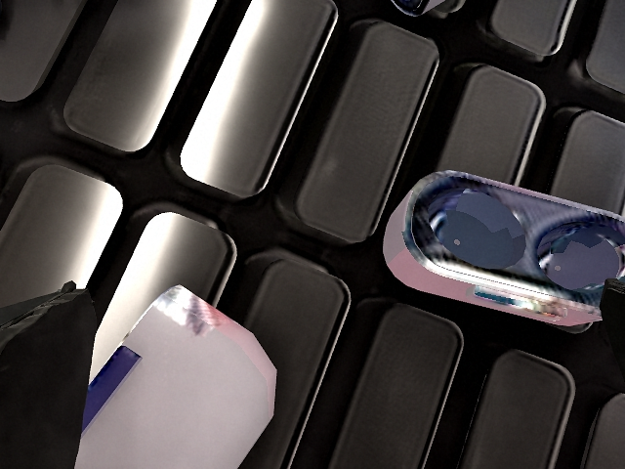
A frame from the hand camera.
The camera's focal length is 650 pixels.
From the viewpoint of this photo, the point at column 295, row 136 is 17.6 centimetres away.
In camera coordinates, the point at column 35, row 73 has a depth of 16.4 centimetres.
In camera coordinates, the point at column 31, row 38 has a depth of 16.6 centimetres.
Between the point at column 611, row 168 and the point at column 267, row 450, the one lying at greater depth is the point at column 611, row 168.
